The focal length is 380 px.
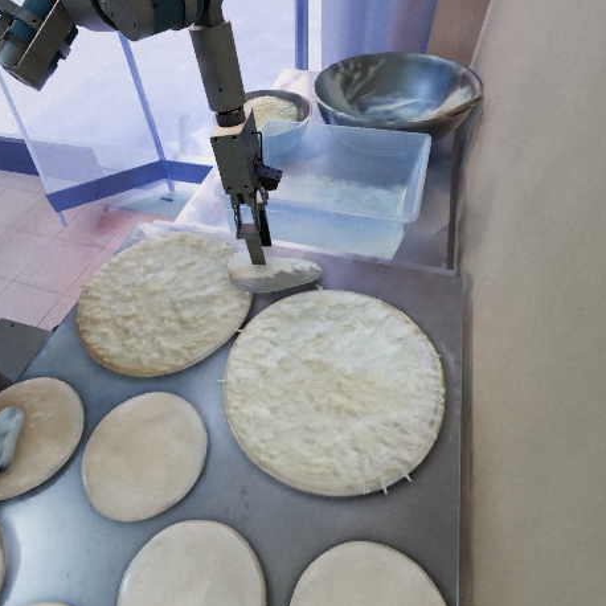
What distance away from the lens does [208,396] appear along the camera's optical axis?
50.5cm

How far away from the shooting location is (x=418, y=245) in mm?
795

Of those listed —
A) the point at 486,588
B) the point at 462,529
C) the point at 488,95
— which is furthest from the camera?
the point at 488,95

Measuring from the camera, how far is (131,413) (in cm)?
47.9

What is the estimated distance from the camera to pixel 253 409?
1.559ft

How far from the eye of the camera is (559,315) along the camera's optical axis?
34.3 centimetres

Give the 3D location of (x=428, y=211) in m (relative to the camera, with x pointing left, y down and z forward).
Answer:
(-0.266, -0.208, 0.860)

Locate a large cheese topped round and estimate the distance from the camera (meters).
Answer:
[119, 312], 0.566 meters

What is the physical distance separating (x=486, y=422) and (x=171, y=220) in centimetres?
181.1

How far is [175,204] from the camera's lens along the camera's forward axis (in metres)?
1.989

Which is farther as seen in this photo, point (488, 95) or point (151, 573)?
point (488, 95)

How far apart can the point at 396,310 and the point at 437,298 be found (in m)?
0.077

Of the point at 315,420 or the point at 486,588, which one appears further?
the point at 315,420

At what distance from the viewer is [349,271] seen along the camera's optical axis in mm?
642

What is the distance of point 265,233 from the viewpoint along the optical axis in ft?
2.065

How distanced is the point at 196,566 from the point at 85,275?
5.365 feet

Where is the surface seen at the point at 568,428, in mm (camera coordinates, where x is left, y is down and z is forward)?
(-187, 88, 295)

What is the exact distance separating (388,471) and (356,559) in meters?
0.092
